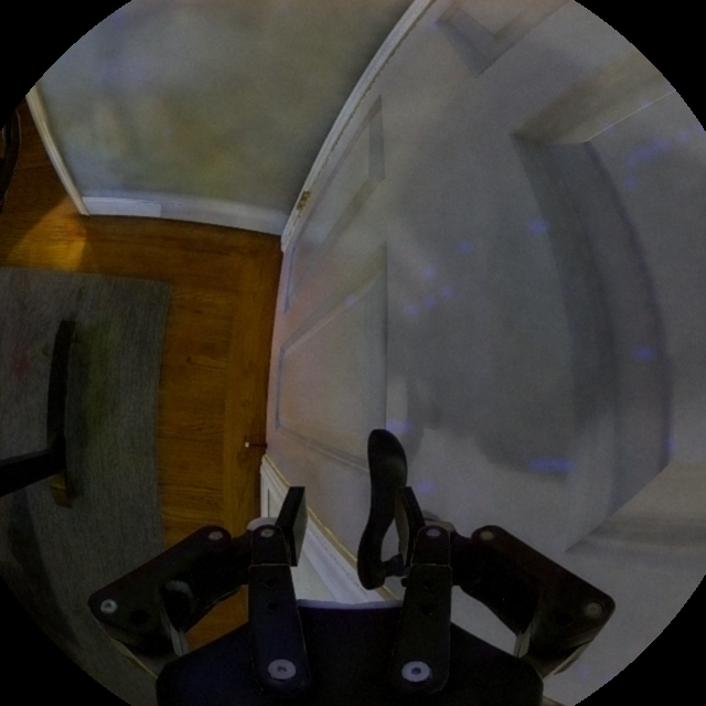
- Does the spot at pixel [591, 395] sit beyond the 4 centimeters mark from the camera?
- yes
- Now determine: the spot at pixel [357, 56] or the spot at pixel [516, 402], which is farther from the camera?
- the spot at pixel [357, 56]
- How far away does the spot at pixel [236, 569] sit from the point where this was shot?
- 8 centimeters
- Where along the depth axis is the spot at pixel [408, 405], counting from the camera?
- 23 centimeters
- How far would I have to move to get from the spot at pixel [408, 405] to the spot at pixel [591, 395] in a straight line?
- 14 centimeters
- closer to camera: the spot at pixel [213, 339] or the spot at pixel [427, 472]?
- the spot at pixel [427, 472]
